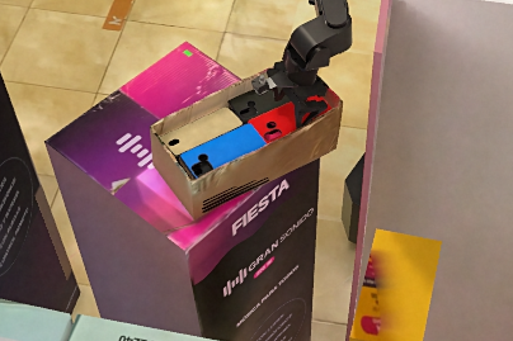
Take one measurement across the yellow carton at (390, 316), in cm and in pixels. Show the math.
Actual size ≈ 10.3 cm
Endpoints: (357, 310), (426, 324)
Size in the image = √((426 - 357)² + (324 - 310)²) = 70 px
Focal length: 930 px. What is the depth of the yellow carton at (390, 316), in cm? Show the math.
Distance = focal length × actual size / size in the image = 930 × 10.3 / 70 = 136.8 cm
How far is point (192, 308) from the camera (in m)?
1.988
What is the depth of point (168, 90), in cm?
205.5
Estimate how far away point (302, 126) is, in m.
1.822
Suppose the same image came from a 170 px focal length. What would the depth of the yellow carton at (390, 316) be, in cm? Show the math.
Distance = focal length × actual size / size in the image = 170 × 10.3 / 70 = 25.0 cm
